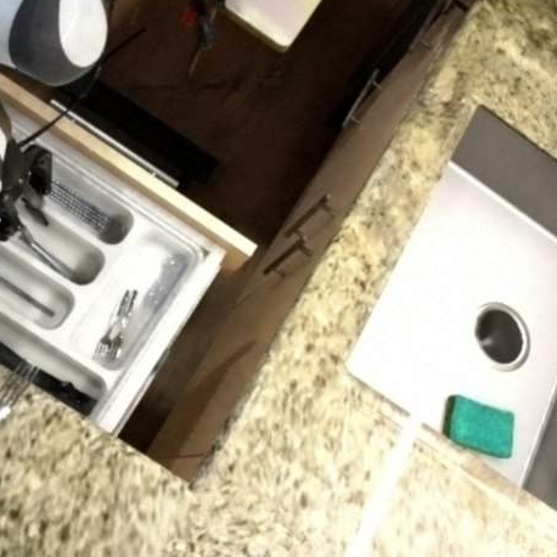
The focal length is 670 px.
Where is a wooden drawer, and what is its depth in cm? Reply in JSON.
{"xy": [212, 241], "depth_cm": 89.5}
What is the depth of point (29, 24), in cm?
56.0
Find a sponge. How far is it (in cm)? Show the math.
Location: (479, 434)
Opposite edges: (445, 415), (513, 437)
Apparent size = √((513 - 445)² + (437 - 415)²) = 71 px
True size ≈ 11.1 cm
Depth = focal length · true size / apparent size = 670 · 11.1 / 71 = 104.7 cm
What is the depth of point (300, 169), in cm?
188.5
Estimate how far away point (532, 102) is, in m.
1.04
